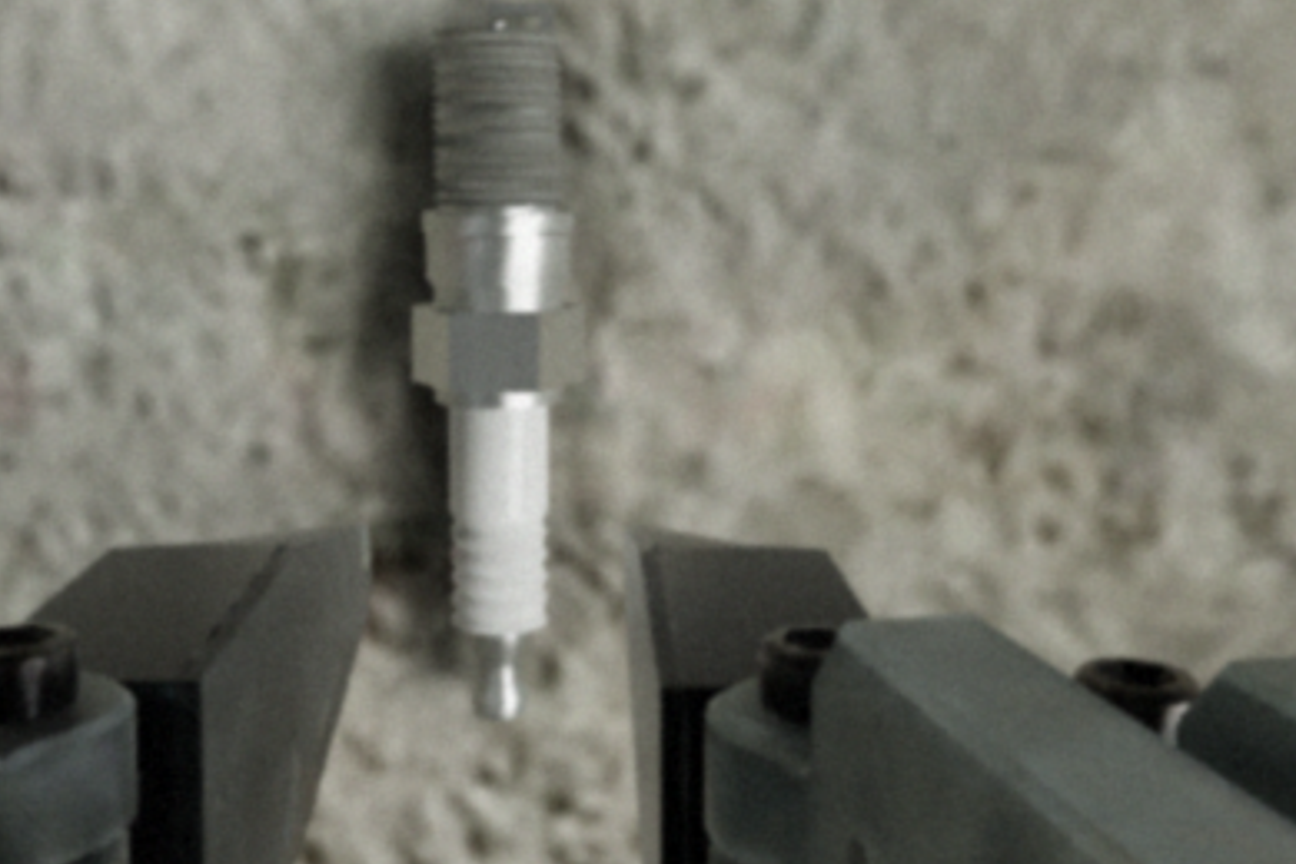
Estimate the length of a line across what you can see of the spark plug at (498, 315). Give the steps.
Actual size ≈ 7.6 cm
Endpoints: (498, 4), (498, 721)
Size in the image = 721 − 4 = 717 px
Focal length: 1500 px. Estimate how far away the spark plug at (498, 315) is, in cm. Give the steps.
Distance = focal length × actual size / size in the image = 1500 × 7.6 / 717 = 15.9 cm
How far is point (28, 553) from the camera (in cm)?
16.9
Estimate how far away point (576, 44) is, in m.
0.167
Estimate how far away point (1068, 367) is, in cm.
16.9
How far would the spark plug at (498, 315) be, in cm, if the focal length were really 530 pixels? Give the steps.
Distance = focal length × actual size / size in the image = 530 × 7.6 / 717 = 5.6 cm
